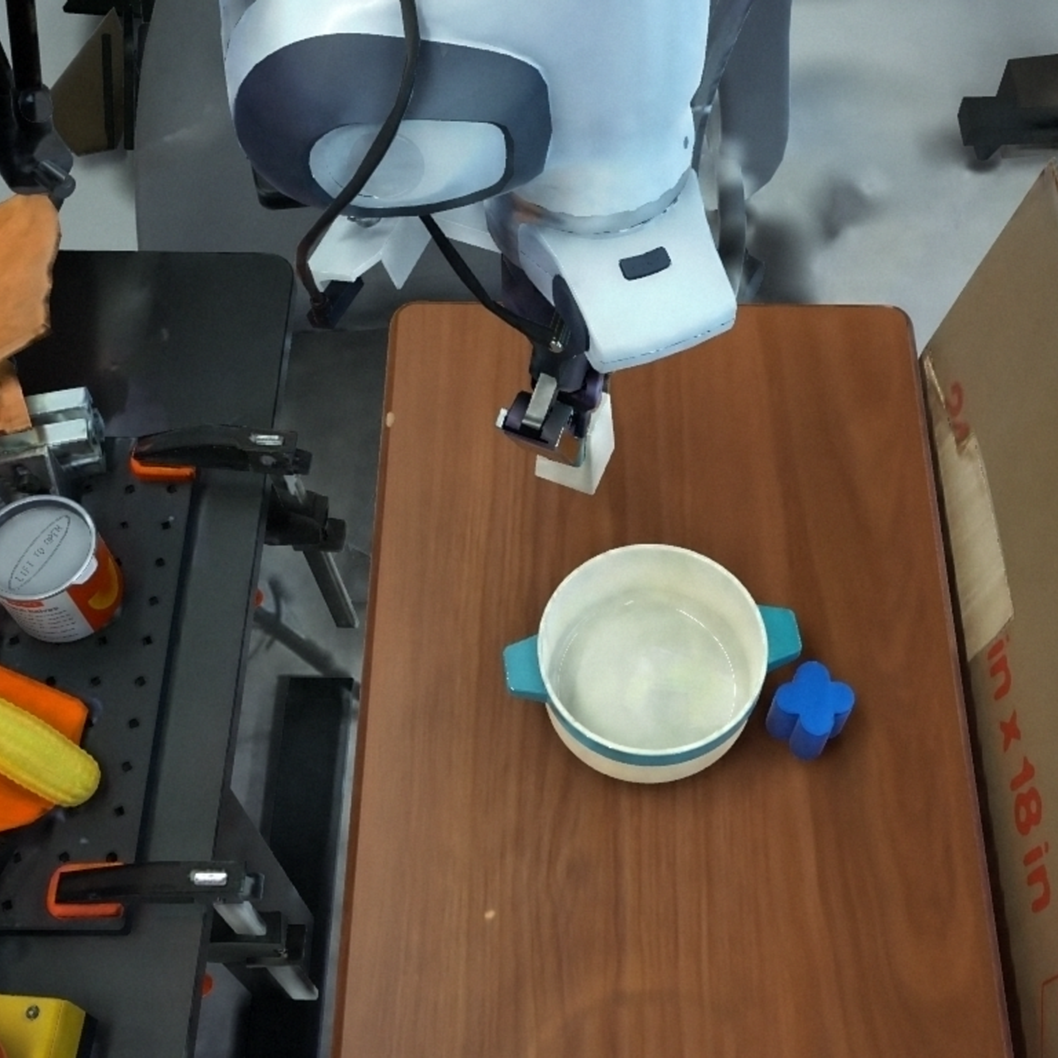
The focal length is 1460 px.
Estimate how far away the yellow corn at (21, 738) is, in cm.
73.0
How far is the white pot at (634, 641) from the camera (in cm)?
81.0
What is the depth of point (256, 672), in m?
1.64
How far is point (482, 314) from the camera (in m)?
0.97
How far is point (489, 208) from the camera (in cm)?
61.1
